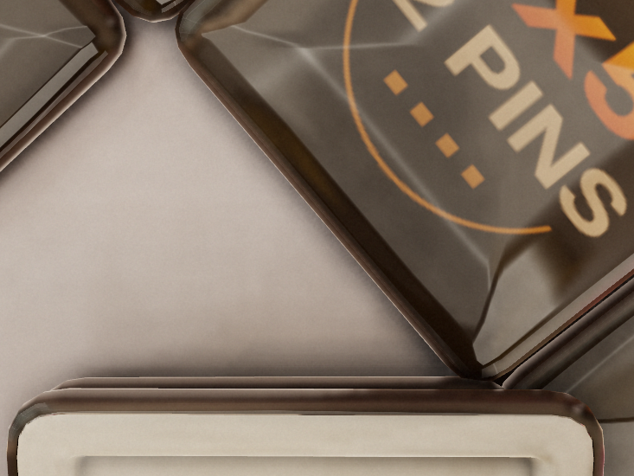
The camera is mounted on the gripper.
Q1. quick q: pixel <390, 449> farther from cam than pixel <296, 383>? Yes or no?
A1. no

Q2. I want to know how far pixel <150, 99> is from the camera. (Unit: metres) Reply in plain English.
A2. 0.108 m from the camera.

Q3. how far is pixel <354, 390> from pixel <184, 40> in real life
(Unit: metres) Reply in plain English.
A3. About 0.039 m apart.

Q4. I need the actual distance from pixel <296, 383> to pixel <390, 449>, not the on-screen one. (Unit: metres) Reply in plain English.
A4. Somewhere around 0.023 m.

